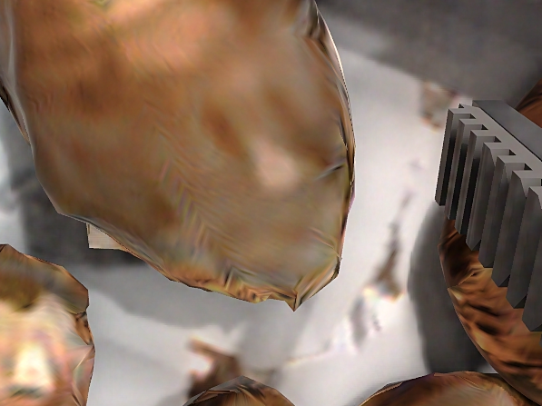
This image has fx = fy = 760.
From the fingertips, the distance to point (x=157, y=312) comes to 62 mm.
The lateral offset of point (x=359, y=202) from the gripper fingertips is 33 mm to the right.
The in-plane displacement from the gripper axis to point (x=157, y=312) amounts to 6 mm to the left and 48 mm down.
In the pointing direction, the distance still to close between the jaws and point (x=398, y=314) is 39 mm.
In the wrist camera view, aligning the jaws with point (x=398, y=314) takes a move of 43 mm to the right and 50 mm down.
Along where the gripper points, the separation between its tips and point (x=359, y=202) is 40 mm.
